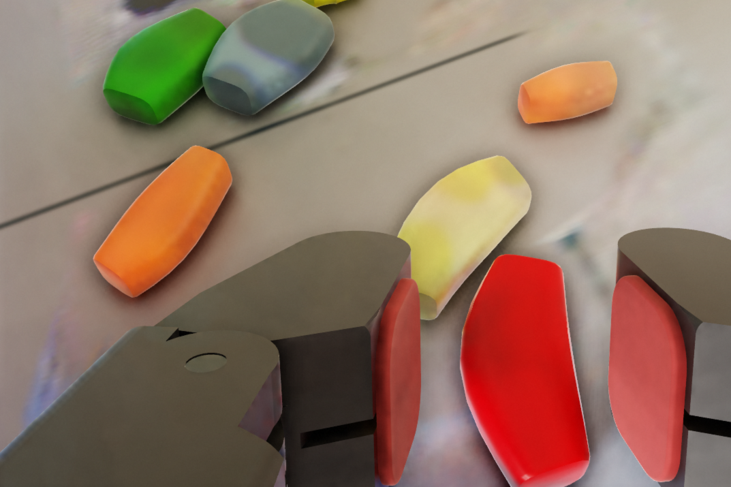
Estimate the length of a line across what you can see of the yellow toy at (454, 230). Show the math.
Physical size: about 2.3 cm
Edge pixels: (419, 200), (485, 257)
Size in the image = sqrt((485 - 419)^2 + (257 - 200)^2) = 87 px
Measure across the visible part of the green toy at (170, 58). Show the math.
Physical size: about 4.3 cm
Edge pixels: (112, 109), (217, 19)
Size in the image = sqrt((217 - 112)^2 + (109 - 19)^2) = 138 px
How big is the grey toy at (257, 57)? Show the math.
Physical size: about 4.5 cm
Edge pixels: (207, 96), (321, 10)
Size in the image = sqrt((321 - 207)^2 + (96 - 10)^2) = 143 px
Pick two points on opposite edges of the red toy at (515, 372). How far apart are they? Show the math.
Physical size: about 2.6 cm
Edge pixels: (462, 381), (574, 364)
Size in the image = sqrt((574 - 462)^2 + (381 - 364)^2) = 113 px
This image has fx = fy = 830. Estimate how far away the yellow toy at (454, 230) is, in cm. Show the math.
Depth = focal length * physical size / size in the image = 830 * 2.3 / 87 = 21.9 cm
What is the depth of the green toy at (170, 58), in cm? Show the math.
Depth = focal length * physical size / size in the image = 830 * 4.3 / 138 = 25.9 cm
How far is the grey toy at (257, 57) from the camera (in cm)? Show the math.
Depth = focal length * physical size / size in the image = 830 * 4.5 / 143 = 26.1 cm
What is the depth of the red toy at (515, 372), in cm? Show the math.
Depth = focal length * physical size / size in the image = 830 * 2.6 / 113 = 19.1 cm
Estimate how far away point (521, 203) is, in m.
0.22
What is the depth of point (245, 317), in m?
0.14
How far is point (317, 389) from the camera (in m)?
0.14
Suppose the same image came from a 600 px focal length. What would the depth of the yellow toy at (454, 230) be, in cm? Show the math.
Depth = focal length * physical size / size in the image = 600 * 2.3 / 87 = 15.9 cm
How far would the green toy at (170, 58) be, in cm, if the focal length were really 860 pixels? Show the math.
Depth = focal length * physical size / size in the image = 860 * 4.3 / 138 = 26.8 cm
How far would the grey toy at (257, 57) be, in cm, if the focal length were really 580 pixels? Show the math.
Depth = focal length * physical size / size in the image = 580 * 4.5 / 143 = 18.3 cm
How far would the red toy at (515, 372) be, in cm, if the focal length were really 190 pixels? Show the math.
Depth = focal length * physical size / size in the image = 190 * 2.6 / 113 = 4.4 cm
